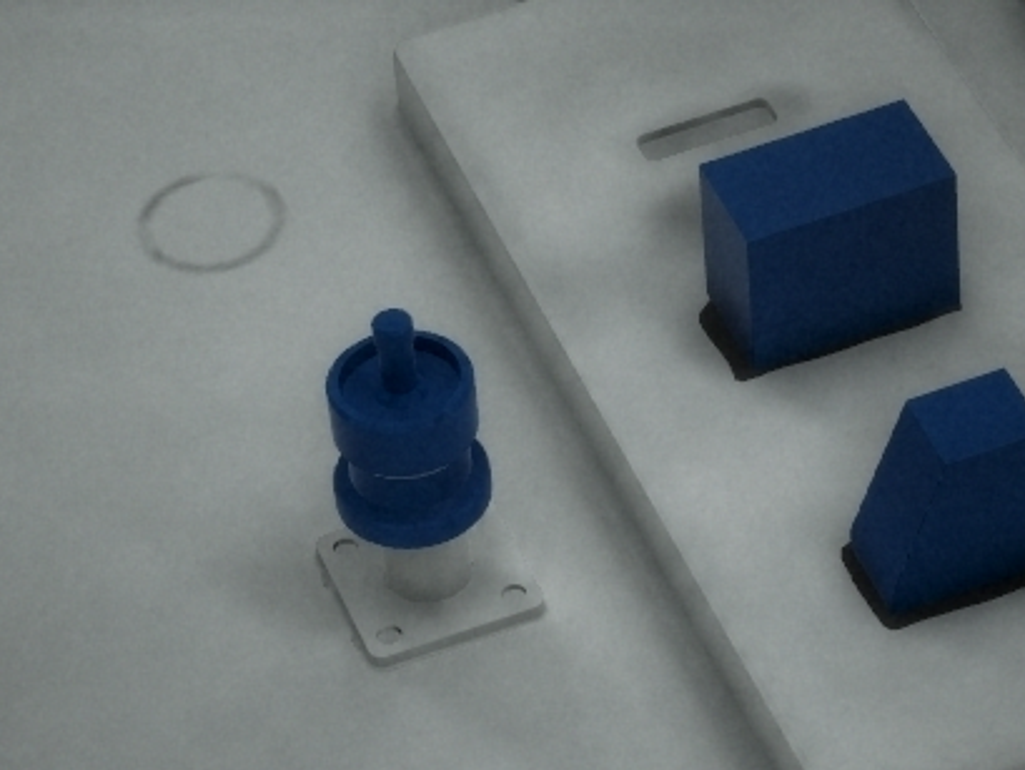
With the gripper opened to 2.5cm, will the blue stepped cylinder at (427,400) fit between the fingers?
yes

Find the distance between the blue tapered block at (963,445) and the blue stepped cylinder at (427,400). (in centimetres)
Roughly 4.9cm.

